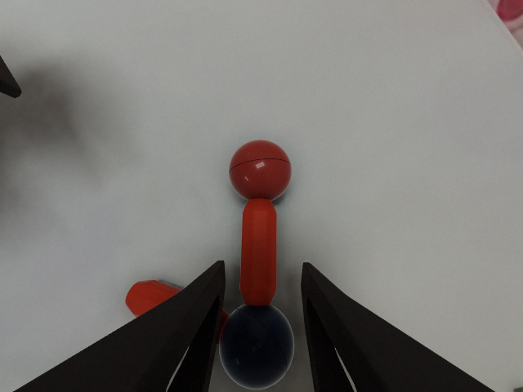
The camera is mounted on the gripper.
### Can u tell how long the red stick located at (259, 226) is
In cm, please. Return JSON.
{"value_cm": 5.0}

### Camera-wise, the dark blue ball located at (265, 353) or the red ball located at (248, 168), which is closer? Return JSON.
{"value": "dark blue ball"}

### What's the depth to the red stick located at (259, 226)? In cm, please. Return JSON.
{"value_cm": 11.9}

